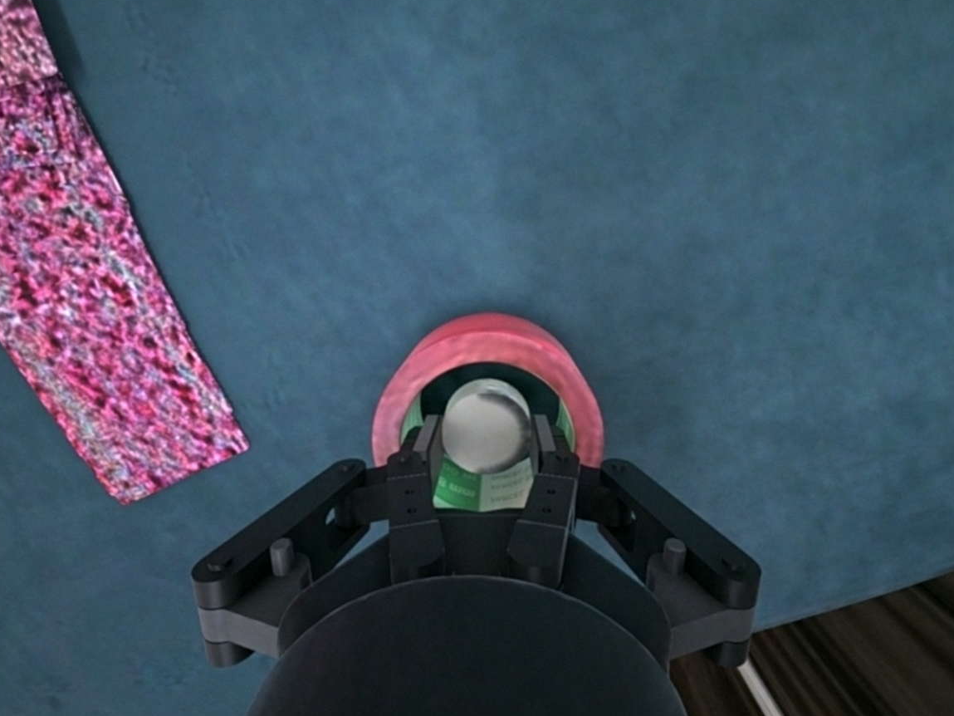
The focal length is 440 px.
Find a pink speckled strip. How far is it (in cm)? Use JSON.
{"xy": [115, 344], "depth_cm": 22.5}
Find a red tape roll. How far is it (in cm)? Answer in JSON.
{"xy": [403, 412], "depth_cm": 18.4}
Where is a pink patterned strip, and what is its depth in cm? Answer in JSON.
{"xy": [30, 232], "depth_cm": 21.1}
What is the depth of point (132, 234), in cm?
21.2
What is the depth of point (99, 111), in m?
0.201
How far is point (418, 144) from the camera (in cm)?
20.5
